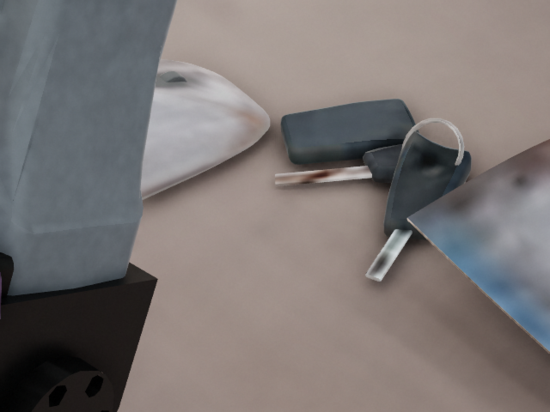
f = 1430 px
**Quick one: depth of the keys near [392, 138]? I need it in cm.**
63.4

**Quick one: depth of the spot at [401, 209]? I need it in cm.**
59.7

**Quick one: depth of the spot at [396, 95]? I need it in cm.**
67.3

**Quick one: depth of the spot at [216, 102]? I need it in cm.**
63.2

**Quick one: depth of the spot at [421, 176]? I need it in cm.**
61.2

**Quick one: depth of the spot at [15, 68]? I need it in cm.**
32.9

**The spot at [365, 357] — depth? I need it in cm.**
54.9

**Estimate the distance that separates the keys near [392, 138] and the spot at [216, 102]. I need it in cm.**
7.9

